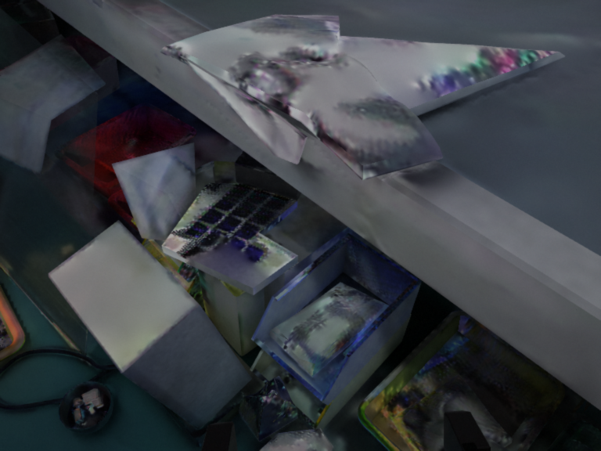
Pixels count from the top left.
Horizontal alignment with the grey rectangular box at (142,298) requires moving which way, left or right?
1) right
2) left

2) left

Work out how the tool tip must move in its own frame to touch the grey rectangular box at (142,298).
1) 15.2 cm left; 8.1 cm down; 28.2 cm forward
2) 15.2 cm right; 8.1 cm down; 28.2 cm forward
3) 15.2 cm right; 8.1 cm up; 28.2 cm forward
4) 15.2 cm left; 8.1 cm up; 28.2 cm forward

1) 15.2 cm left; 8.1 cm down; 28.2 cm forward

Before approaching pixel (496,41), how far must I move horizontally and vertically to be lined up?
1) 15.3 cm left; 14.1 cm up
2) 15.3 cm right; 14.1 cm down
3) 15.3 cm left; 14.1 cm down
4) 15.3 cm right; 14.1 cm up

4) 15.3 cm right; 14.1 cm up

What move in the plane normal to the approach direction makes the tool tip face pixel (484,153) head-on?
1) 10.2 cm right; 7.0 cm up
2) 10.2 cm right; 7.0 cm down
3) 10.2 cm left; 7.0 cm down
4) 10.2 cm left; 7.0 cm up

1) 10.2 cm right; 7.0 cm up

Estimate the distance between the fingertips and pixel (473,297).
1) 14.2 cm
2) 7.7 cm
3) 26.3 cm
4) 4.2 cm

1) 14.2 cm

